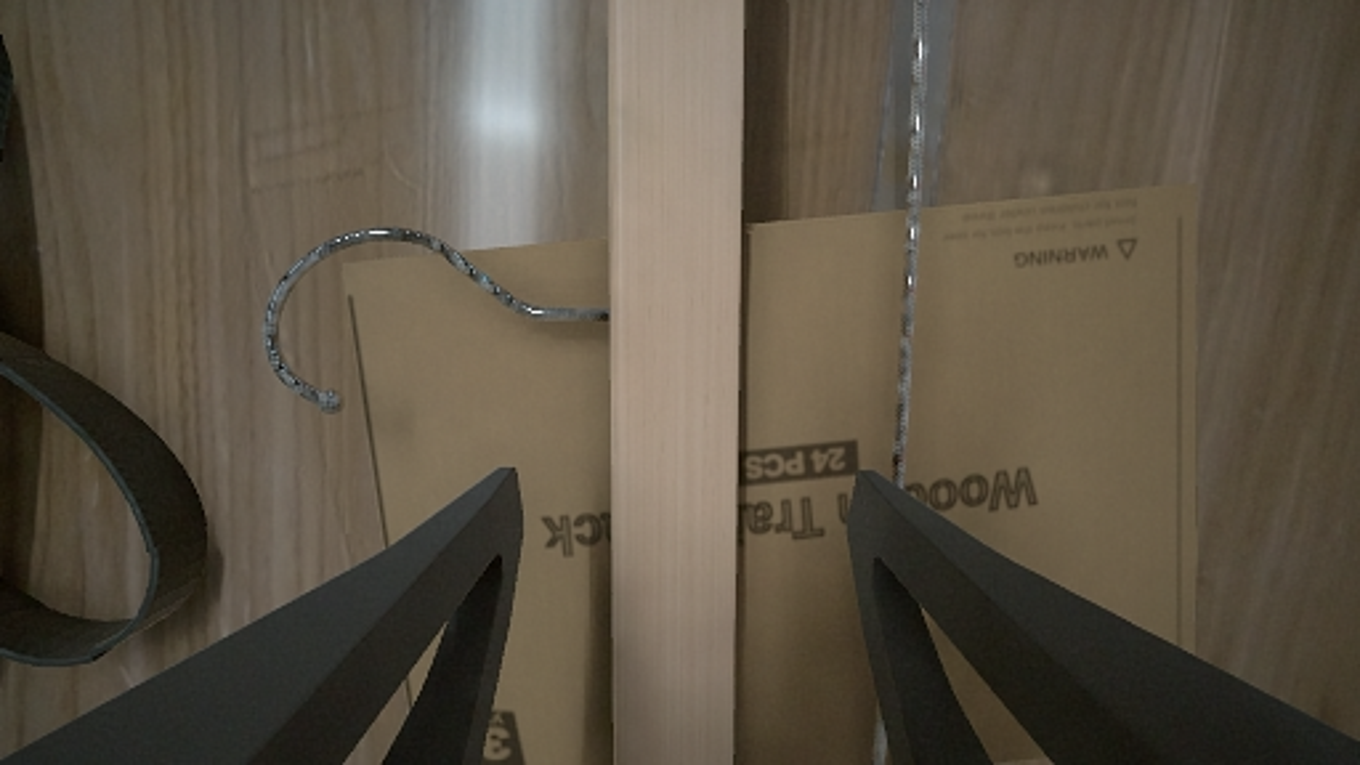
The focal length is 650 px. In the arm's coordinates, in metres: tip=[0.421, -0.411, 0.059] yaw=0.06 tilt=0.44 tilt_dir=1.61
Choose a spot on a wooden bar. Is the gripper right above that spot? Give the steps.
Wooden bar: pixel (689, 516)
Going straight down, the gripper lands at: (682, 460)
Offset right in the picture ≈ 0.001 m
Offset up in the picture ≈ -0.012 m
Picture right, in the arm's axes = (cos(yaw), sin(yaw)) = (cos(0.06), sin(0.06)) = (0.998, 0.060)
Picture up, in the arm's axes = (-sin(yaw), cos(yaw)) = (-0.060, 0.998)
Move = offset right × picture right + offset up × picture up = 0.001 × (0.998, 0.060) + (-0.012) × (-0.060, 0.998) = (0.002, -0.012) m
New position = tip + move = (0.421, -0.411) + (0.002, -0.012) = (0.423, -0.423) m
Distance to move = √(0.002² + (-0.012)²) = 0.012 m
Lined up (within 0.02 m)? 0.012 < 0.02, so yes
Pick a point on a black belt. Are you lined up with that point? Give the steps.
Black belt: pixel (144, 490)
Going straight down, the gripper lands at: (682, 460)
Offset right in the picture ≈ -0.166 m
Offset up in the picture ≈ -0.025 m
Picture right, in the arm's axes = (cos(yaw), sin(yaw)) = (cos(0.06), sin(0.06)) = (0.998, 0.060)
Picture up, in the arm's axes = (-sin(yaw), cos(yaw)) = (-0.060, 0.998)
Move = offset right × picture right + offset up × picture up = -0.166 × (0.998, 0.060) + (-0.025) × (-0.060, 0.998) = (-0.164, -0.035) m
New position = tip + move = (0.421, -0.411) + (-0.164, -0.035) = (0.257, -0.446) m
Distance to move = √((-0.164)² + (-0.035)²) = 0.168 m
Lined up (within 0.02 m)? 0.168 ≥ 0.02, so no
